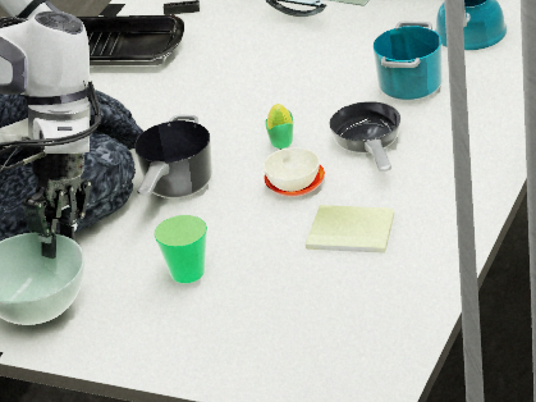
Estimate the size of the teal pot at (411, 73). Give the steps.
Real size ≈ 11.0 cm
Endpoints: (374, 60), (442, 60)
Size in pixels = 442 − 374 = 68 px
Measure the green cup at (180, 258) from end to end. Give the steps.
Real size ≈ 10.0 cm
Endpoints: (180, 215), (180, 282)
Size in pixels = 282 − 215 = 67 px
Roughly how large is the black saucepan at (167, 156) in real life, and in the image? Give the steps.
Real size ≈ 11.5 cm
Endpoints: (137, 158), (210, 154)
Size in pixels = √((210 − 137)² + (158 − 154)²) = 73 px
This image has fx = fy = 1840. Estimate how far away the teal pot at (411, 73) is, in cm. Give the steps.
Depth = focal length × real size / size in pixels = 1840 × 11.0 / 68 = 297.6 cm
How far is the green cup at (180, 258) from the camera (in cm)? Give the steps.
Depth = focal length × real size / size in pixels = 1840 × 10.0 / 67 = 274.6 cm
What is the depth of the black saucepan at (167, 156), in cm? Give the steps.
Depth = focal length × real size / size in pixels = 1840 × 11.5 / 73 = 289.9 cm
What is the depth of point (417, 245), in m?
2.71
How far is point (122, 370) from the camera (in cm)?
256.5
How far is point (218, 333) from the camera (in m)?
2.60
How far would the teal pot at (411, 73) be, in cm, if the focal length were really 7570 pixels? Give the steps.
Depth = focal length × real size / size in pixels = 7570 × 11.0 / 68 = 1224.6 cm
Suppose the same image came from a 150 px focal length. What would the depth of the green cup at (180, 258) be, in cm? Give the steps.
Depth = focal length × real size / size in pixels = 150 × 10.0 / 67 = 22.4 cm
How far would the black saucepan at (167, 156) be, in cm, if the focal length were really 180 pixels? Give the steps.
Depth = focal length × real size / size in pixels = 180 × 11.5 / 73 = 28.4 cm
